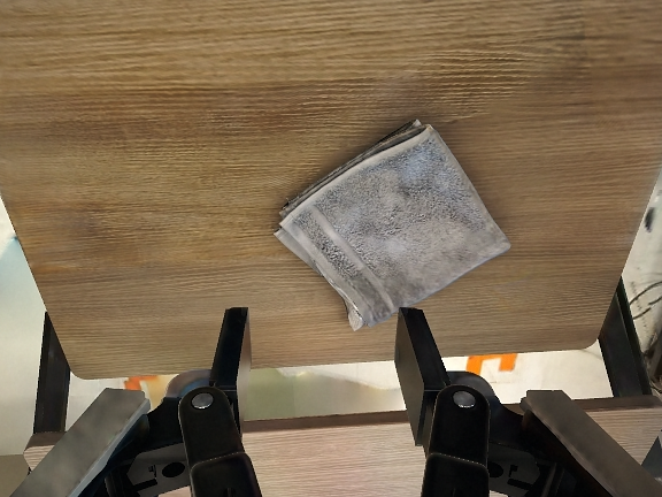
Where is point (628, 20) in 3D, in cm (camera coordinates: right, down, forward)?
(24.0, -18.5, 44.5)

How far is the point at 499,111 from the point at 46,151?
0.404 m

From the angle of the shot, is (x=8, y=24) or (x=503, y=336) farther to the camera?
(x=503, y=336)

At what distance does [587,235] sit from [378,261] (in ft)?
0.725

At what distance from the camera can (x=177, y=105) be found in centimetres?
44.4

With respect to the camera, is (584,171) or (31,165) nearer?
(31,165)

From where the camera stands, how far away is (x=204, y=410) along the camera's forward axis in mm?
121

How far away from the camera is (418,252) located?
0.528 metres

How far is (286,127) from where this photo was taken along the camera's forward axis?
0.465 metres

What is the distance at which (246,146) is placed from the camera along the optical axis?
1.545 ft

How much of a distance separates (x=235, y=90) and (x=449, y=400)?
0.375 m

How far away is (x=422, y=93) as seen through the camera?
18.15 inches

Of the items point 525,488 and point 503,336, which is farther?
point 503,336

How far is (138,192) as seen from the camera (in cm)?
48.5

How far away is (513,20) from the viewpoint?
1.427ft

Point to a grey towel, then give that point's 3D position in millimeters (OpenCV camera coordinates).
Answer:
(369,215), at (35, -31, 496)

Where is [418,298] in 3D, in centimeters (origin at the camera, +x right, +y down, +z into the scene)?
(9.1, 5.2, 55.5)

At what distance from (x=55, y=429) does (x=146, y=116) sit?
37.1 centimetres
